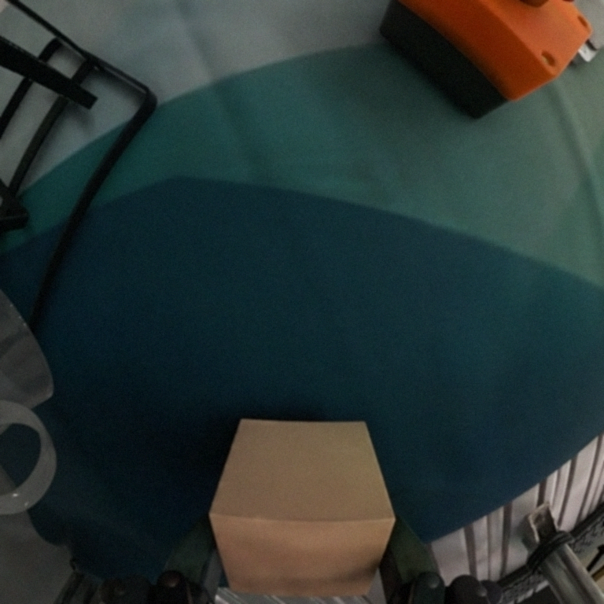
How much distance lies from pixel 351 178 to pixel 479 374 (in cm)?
12.9

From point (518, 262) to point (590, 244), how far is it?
0.243ft

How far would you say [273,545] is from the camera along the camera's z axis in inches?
3.10

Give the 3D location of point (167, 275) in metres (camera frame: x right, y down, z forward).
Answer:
(-0.067, -0.013, 0.141)

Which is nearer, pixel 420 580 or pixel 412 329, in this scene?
pixel 420 580

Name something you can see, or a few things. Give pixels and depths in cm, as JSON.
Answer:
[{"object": "light wooden block", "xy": [302, 537], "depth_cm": 7.8}, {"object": "black cup rack", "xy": [71, 86], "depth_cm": 8.3}]

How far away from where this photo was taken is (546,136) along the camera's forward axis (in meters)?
0.125

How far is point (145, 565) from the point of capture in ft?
0.604

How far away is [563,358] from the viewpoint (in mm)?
153

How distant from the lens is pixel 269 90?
124 mm

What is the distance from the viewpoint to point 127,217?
135 millimetres

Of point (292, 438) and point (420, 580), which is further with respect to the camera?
point (292, 438)

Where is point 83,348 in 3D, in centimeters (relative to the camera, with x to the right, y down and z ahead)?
(-13.0, 2.8, 14.9)

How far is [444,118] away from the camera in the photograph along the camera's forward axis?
4.97 inches

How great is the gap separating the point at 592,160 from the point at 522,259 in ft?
0.350

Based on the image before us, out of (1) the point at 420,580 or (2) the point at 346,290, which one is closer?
(1) the point at 420,580

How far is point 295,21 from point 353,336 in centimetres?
17.3

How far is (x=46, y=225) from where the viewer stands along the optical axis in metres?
0.134
